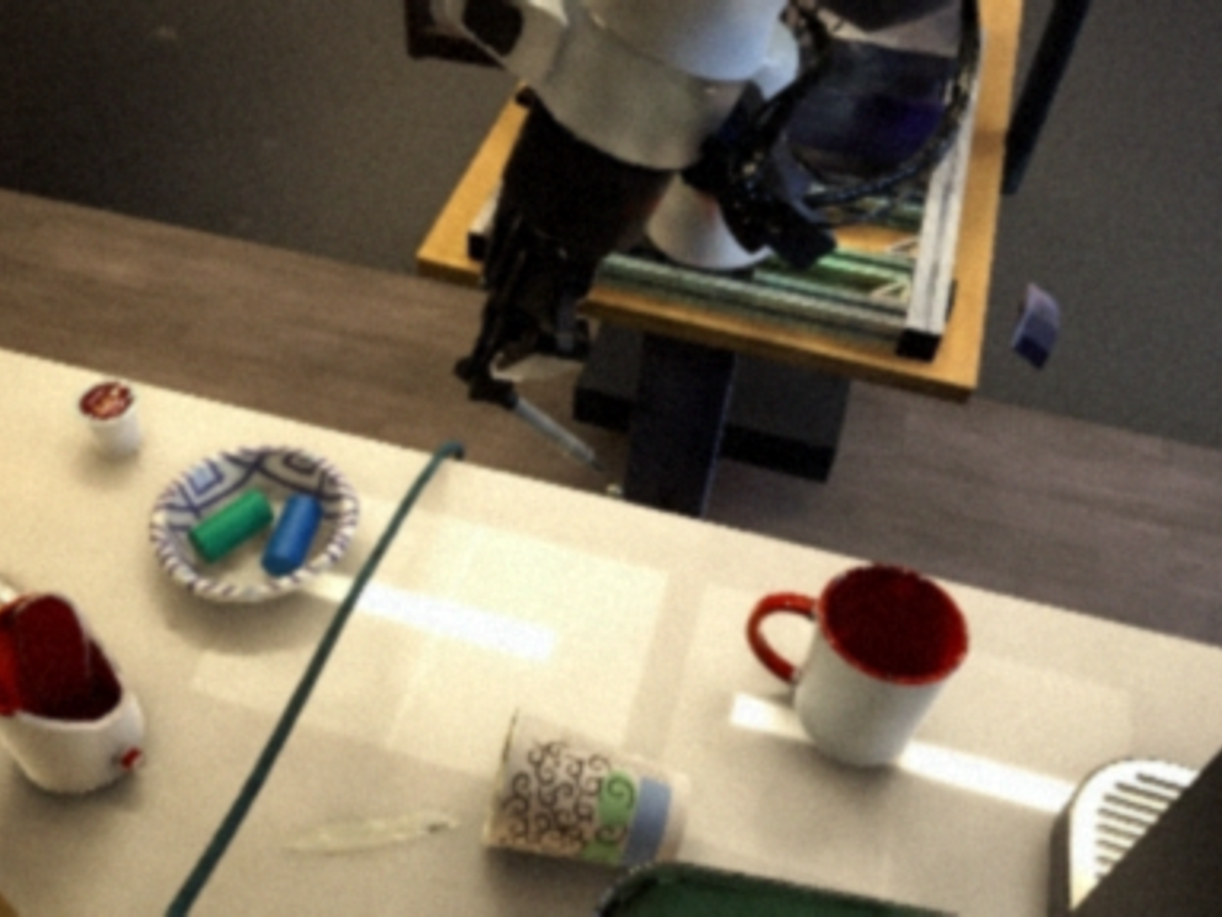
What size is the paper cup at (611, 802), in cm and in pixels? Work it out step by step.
Actual span ≈ 11.6 cm
Edges: (496, 774), (687, 821)
Span in pixels = √((687 - 496)² + (821 - 774)²) = 197 px
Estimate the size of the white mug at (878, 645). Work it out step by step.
Actual span ≈ 12.3 cm
Edges: (796, 700), (951, 597)
Span in pixels = √((951 - 796)² + (700 - 597)²) = 186 px
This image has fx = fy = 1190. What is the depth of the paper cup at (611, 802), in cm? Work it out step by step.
Distance from the camera = focal length × actual span / span in pixels = 1190 × 11.6 / 197 = 70.1 cm
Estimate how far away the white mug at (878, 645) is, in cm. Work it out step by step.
Distance from the camera = focal length × actual span / span in pixels = 1190 × 12.3 / 186 = 78.7 cm
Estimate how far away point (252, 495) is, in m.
0.90
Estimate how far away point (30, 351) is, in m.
2.31
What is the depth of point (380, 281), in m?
2.46
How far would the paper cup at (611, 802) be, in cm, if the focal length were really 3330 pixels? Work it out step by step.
Distance from the camera = focal length × actual span / span in pixels = 3330 × 11.6 / 197 = 196.1 cm
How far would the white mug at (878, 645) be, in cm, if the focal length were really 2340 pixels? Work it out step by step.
Distance from the camera = focal length × actual span / span in pixels = 2340 × 12.3 / 186 = 154.7 cm
